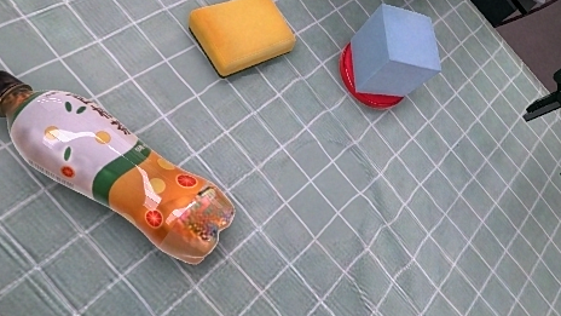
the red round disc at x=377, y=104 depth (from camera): 432 millimetres
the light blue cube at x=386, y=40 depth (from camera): 372 millimetres
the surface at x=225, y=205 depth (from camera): 290 millimetres
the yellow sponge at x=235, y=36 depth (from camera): 371 millimetres
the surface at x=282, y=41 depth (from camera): 390 millimetres
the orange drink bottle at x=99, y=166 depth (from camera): 266 millimetres
